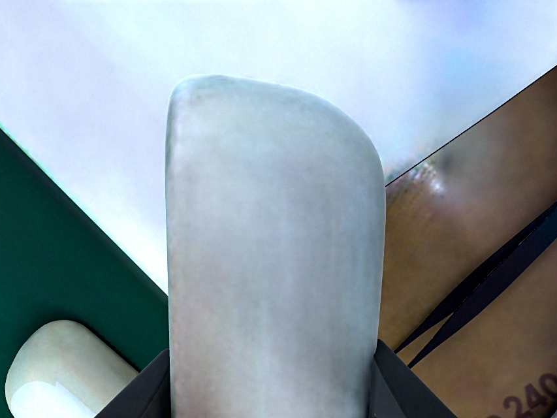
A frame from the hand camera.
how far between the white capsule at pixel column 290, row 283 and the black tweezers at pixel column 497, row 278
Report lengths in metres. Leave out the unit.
0.153

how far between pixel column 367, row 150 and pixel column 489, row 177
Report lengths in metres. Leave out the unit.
0.141

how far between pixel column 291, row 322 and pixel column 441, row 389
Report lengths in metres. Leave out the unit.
0.181

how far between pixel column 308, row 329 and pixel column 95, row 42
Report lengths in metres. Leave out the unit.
0.154

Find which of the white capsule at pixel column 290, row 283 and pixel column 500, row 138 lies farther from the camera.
pixel column 500, row 138

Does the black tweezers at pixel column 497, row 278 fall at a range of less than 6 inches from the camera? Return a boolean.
False

